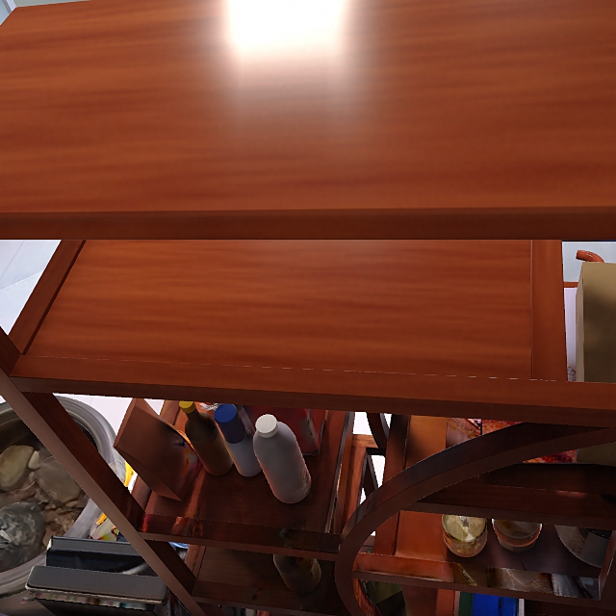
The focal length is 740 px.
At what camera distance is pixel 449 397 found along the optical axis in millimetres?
683

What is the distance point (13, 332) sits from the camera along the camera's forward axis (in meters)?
0.846

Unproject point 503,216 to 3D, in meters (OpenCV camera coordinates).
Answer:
(0.131, -0.061, 0.492)

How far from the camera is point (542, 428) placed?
711mm

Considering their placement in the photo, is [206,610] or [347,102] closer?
[347,102]

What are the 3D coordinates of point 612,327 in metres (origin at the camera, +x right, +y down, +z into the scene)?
(0.360, 0.023, 0.869)

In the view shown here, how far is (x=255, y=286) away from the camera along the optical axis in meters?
0.832

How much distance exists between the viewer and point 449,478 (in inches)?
31.18

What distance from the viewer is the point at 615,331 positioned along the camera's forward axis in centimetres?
86.5

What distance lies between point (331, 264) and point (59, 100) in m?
0.330

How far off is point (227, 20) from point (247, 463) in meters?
0.633

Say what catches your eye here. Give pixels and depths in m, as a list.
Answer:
- amber bottle (205, 438): 1.061 m

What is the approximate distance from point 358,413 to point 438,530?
5.569 ft

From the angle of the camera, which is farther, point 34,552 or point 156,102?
point 34,552

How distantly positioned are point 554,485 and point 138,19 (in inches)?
27.02

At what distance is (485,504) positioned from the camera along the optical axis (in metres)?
0.832

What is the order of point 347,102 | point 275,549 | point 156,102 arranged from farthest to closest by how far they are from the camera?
point 275,549, point 156,102, point 347,102

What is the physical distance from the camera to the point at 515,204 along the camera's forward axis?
0.489 meters
